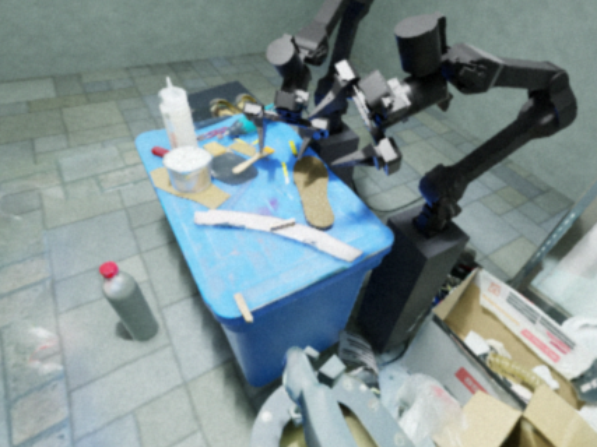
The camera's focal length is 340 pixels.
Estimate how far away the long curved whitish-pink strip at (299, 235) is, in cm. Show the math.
Physical span ≈ 35.6 cm
Opposite edges: (203, 212), (363, 251)
Span in the image = √((363 - 203)² + (251 - 212)²) = 165 px
Distance from the camera = focal length · physical span / span in the image = 340 · 35.6 / 165 = 73.4 cm
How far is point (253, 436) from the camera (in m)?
0.571
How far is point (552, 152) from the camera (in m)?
1.827
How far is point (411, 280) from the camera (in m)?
0.823
